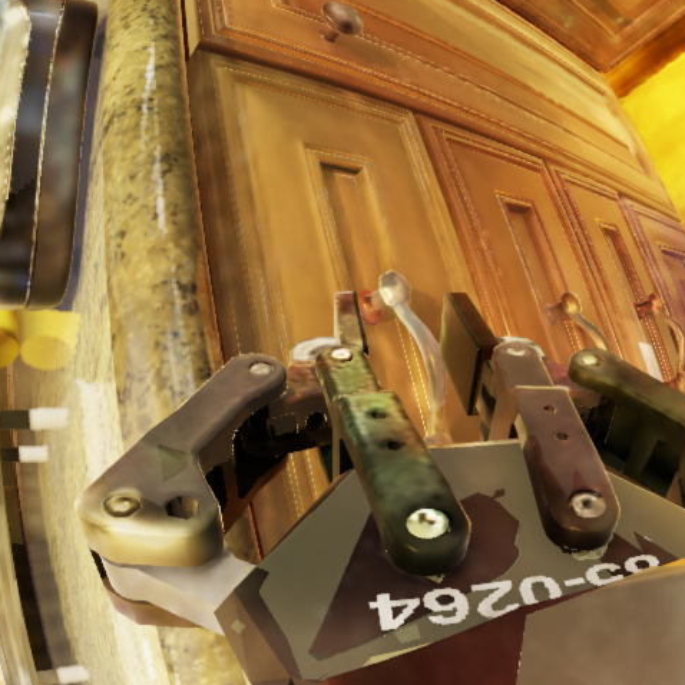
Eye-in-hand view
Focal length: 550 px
For the log: distance between the wooden cabinet near (654,333) and the surface at (632,20)? Reply in plain English.
About 535 millimeters, straight-line.

The surface at (463,519) is how far from the surface at (310,422)? Reply in plain English.
That's roughly 59 millimeters.

How far into the scene is the wooden cabinet near (654,333), counting from the camera? Reply in plain English.
Roughly 469 millimeters from the viewpoint.

Compare the depth of the surface at (381,459) and the surface at (310,422). Which is farther? Reply in plain English.
Looks like the surface at (310,422).

what is distance of the surface at (632,20) to the camera
Reply in plain English.
It's 661 millimeters away.

which is deeper the surface at (78,66) or the surface at (389,528)
Reply in plain English.
The surface at (78,66) is further away.

